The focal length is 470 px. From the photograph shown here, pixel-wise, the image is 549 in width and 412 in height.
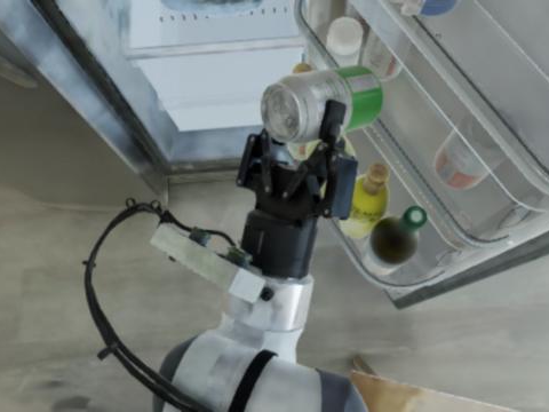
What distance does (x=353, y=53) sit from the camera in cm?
59.9

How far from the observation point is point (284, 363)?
0.396 meters

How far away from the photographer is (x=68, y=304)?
58.30 inches

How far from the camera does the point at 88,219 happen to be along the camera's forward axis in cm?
155.9

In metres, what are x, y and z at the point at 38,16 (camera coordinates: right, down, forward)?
(-0.379, -0.304, 0.771)

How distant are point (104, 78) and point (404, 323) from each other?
1066mm

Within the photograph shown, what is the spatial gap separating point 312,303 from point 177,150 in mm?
629

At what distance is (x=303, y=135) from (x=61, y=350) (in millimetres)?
1310

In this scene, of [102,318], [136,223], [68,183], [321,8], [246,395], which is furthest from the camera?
[136,223]

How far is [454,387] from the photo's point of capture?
136.9 centimetres

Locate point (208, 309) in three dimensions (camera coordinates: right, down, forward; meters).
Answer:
(-0.202, 0.319, 1.461)

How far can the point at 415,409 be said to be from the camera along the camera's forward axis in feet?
2.675

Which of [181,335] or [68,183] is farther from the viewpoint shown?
[181,335]

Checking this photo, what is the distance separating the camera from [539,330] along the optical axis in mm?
1406

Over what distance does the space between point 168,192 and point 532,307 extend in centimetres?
118.6

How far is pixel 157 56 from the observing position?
104.8 cm
